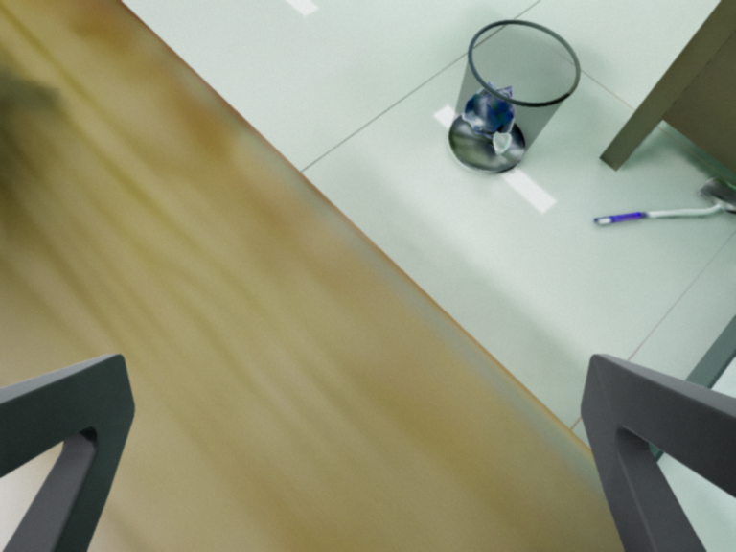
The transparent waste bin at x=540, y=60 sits 1.22 meters from the camera.
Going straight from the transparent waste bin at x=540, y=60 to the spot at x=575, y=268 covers 0.47 meters.
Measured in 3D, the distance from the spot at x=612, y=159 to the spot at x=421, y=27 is 0.62 meters.
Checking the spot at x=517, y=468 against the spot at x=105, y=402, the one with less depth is the spot at x=105, y=402.
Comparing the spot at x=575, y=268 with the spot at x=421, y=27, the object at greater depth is the spot at x=421, y=27.
